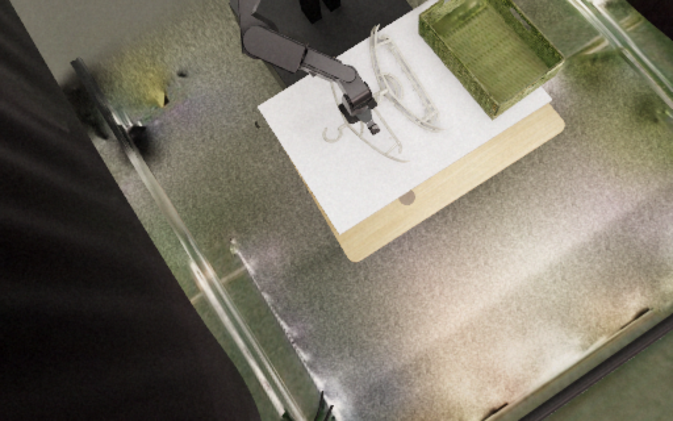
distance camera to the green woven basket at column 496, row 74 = 1.9 m
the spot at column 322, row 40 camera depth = 2.4 m
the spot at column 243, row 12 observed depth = 1.5 m
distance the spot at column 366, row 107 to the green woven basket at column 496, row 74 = 0.5 m
